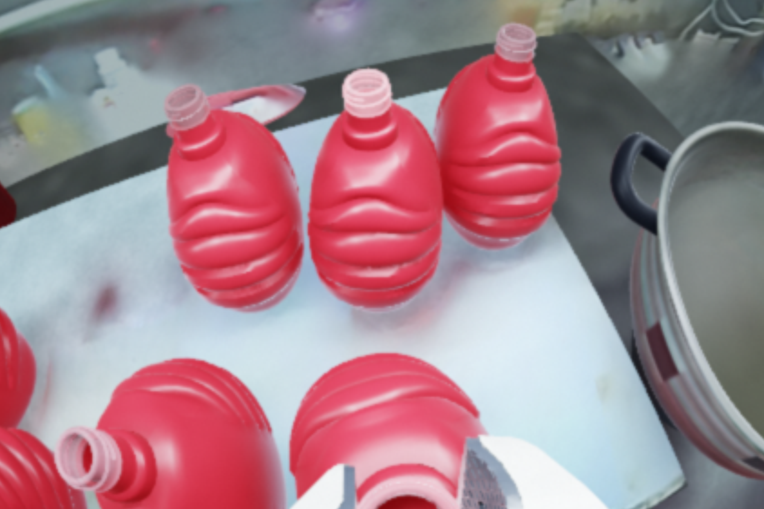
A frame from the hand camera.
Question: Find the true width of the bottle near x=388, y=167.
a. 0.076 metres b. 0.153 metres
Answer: a

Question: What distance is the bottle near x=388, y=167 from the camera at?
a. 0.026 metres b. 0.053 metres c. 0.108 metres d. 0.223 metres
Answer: d

